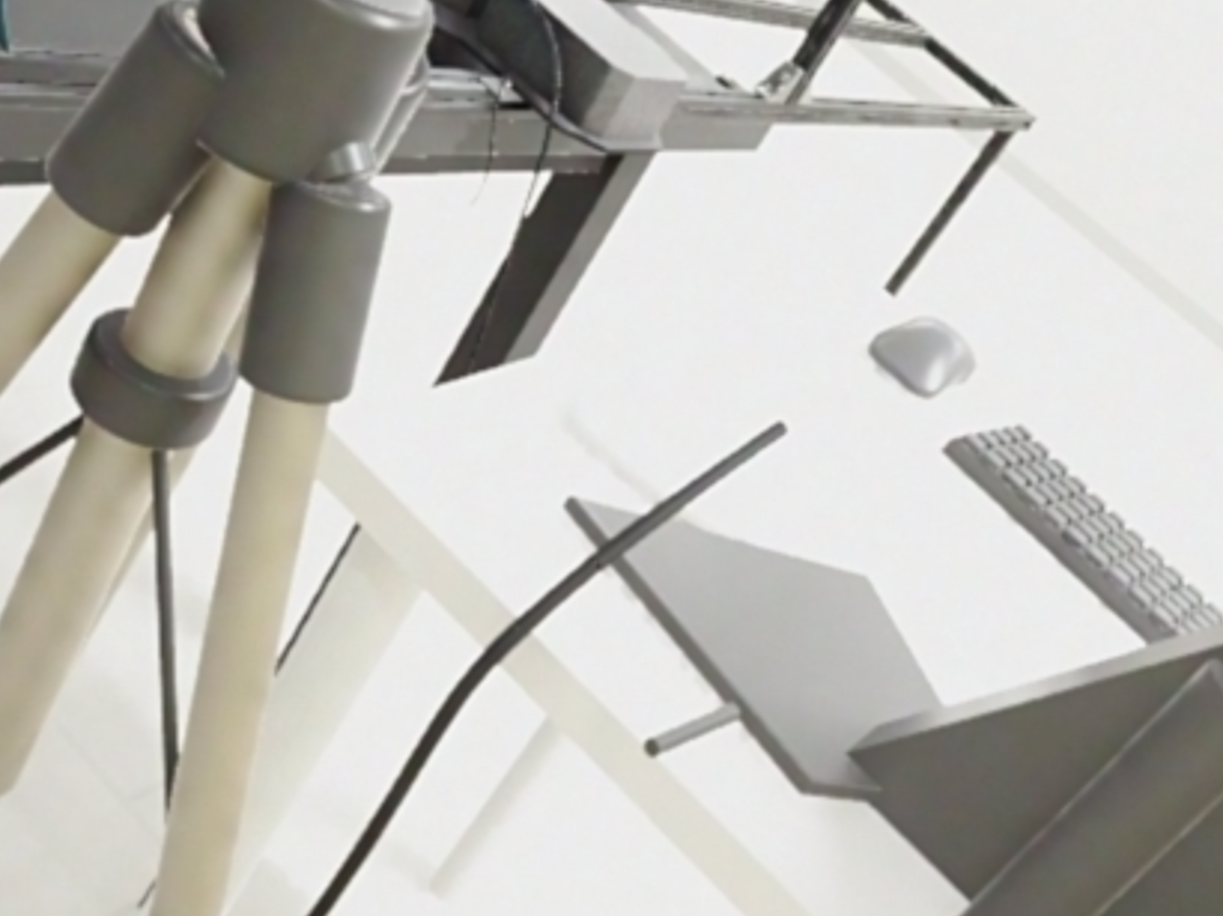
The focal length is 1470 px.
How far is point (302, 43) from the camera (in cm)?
42.5
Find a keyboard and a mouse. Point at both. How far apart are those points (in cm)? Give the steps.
Keyboard: at (1075, 538), depth ≈ 89.4 cm
Mouse: at (926, 371), depth ≈ 97.2 cm
Offset in the image plane ≈ 13.6 cm
Depth offset = 97.2 - 89.4 = 7.8 cm
Straight-line distance = √(offset in the image plane² + depth offset²) = √(13.6² + 7.8²) = 15.7 cm
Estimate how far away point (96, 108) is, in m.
0.442
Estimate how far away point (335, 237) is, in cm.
45.5
